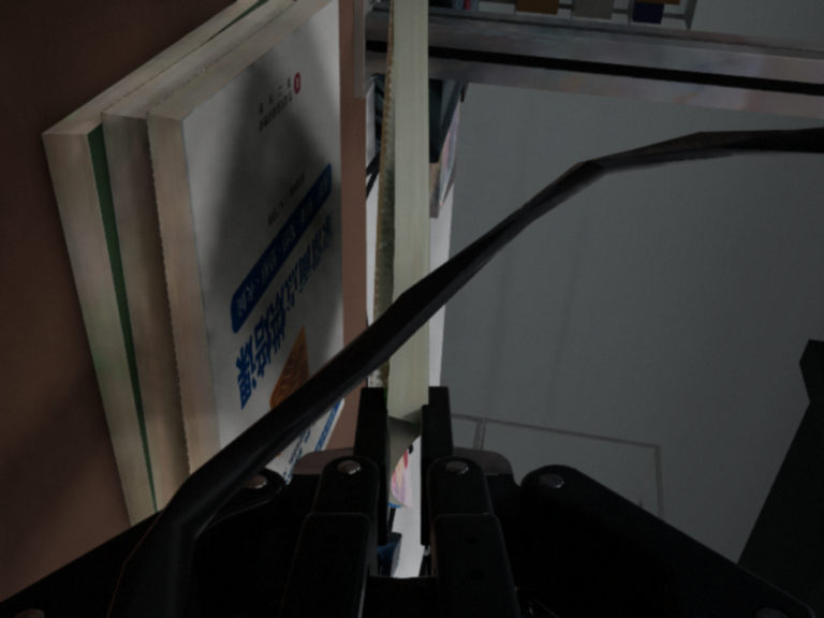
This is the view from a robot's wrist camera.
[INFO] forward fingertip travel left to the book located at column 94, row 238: 6 centimeters.
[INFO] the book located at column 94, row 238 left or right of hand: Left.
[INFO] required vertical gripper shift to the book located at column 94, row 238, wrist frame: Up by 3 centimeters.
